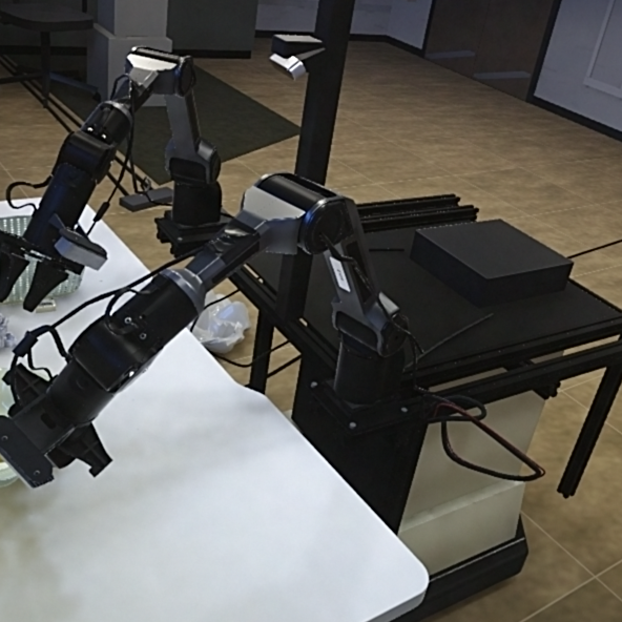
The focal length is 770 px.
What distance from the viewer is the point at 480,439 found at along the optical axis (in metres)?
1.63

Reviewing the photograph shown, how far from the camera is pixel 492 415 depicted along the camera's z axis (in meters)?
1.60

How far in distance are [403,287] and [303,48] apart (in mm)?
585

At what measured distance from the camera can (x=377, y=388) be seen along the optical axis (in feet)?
3.63

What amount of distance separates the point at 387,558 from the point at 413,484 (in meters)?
0.66

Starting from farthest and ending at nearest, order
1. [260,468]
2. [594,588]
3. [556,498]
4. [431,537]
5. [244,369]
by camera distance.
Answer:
[244,369], [556,498], [594,588], [431,537], [260,468]

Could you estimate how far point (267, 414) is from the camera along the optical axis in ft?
3.71

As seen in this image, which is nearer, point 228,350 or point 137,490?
point 137,490

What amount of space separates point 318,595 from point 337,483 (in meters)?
0.18

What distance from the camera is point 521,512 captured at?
2.12 m

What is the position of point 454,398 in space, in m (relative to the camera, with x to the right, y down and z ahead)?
(0.218, 0.133, 1.166)

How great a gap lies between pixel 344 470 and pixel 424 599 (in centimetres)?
33.1

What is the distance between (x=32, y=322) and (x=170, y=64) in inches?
18.38

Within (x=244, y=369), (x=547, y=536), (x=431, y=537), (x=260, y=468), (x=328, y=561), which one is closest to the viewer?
(x=328, y=561)

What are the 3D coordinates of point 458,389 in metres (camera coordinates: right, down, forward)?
(0.236, 0.125, 1.230)

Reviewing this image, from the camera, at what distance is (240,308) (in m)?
2.63

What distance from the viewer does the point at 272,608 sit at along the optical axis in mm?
839

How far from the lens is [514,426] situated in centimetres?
167.6

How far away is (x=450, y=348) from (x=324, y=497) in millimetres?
482

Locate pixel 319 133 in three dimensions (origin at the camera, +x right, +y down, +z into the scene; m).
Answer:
(0.014, -0.280, 1.215)

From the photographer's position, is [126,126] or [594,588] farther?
[594,588]

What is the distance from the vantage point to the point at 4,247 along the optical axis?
103.8 cm

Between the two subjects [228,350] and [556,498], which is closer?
[556,498]
